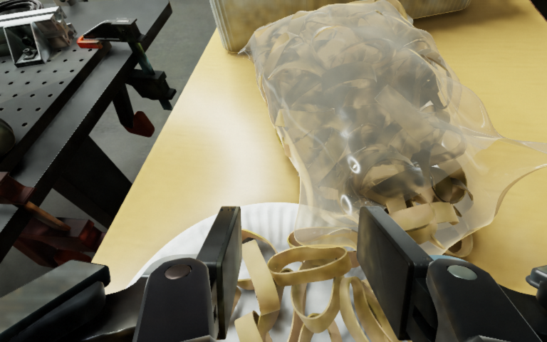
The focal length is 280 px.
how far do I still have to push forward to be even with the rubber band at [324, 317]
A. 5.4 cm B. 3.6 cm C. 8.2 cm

B.

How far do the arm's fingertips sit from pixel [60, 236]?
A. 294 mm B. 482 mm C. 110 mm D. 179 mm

A.

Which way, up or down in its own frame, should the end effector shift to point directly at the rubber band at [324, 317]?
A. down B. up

A.

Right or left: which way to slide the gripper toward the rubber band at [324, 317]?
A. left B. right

B.

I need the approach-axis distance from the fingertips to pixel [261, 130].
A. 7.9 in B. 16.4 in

A.

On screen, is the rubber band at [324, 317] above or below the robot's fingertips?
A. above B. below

B.

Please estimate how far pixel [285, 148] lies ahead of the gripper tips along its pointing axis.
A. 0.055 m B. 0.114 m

B.

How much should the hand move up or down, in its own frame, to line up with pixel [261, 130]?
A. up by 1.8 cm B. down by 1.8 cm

A.

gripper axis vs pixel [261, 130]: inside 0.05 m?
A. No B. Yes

B.

